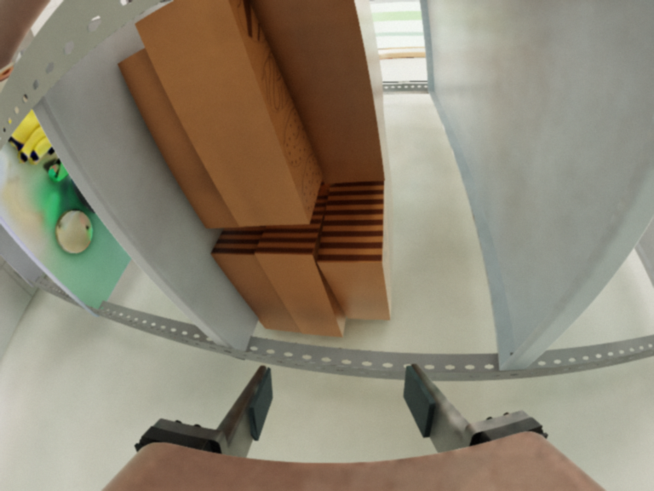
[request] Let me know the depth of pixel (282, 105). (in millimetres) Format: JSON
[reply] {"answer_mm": 169}
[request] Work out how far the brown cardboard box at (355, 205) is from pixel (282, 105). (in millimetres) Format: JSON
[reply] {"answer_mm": 142}
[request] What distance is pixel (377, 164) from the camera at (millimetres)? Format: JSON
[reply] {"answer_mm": 239}
